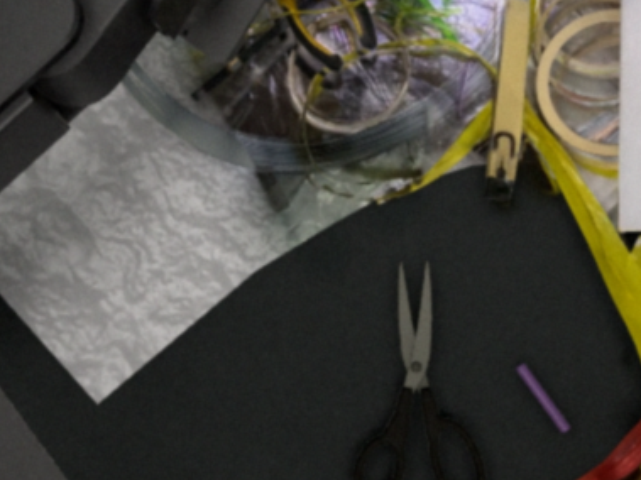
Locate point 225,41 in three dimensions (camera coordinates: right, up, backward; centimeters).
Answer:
(-5.8, 12.1, -57.9)

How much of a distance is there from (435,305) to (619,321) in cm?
12.0

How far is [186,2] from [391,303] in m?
0.26

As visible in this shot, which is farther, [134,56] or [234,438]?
[234,438]

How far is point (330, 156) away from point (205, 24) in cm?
14.2

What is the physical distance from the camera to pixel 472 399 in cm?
65.9

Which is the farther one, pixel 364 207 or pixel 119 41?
pixel 364 207

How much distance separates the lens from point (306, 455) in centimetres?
66.0

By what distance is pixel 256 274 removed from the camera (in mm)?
675

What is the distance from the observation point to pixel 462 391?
0.66m

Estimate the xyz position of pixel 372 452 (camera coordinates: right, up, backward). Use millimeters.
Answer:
(35, -143, -658)

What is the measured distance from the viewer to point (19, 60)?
1.497ft

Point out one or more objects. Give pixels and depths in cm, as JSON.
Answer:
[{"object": "tan utility knife", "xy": [511, 103], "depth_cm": 66.5}, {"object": "black scissors", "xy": [413, 352], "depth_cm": 65.7}]

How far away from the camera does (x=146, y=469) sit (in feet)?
2.18

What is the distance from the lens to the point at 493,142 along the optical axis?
66.3 cm

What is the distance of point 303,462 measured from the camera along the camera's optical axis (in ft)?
2.16

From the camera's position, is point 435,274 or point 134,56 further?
point 435,274

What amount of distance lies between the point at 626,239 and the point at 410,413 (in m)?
0.19
